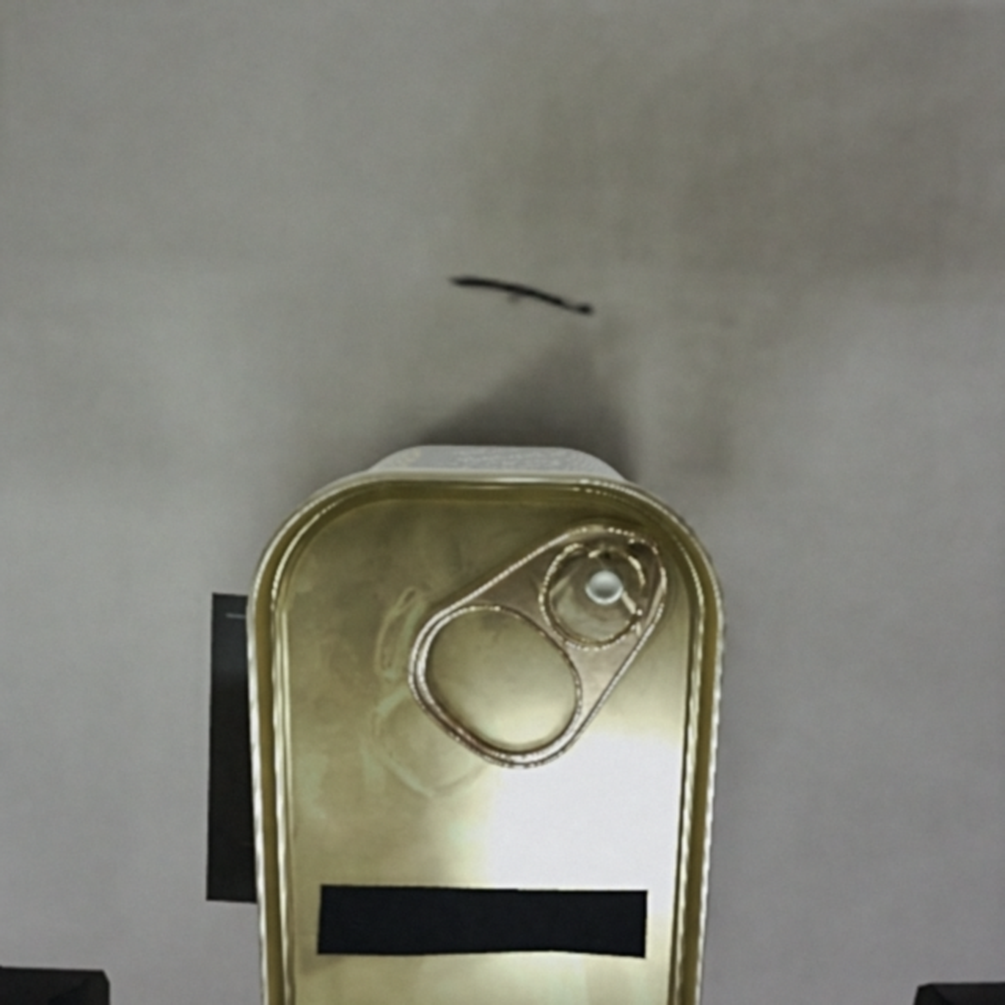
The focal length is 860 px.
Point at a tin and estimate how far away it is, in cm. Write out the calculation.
Position in the image: (479, 589)
Opposite edges: (251, 725), (718, 725)
Size in the image = 718 - 251 = 467 px
Physical size: about 5.6 cm
Depth = focal length * physical size / size in the image = 860 * 5.6 / 467 = 10.3 cm
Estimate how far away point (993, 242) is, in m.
0.14
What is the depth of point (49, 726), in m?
0.16
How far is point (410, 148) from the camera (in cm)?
13.9
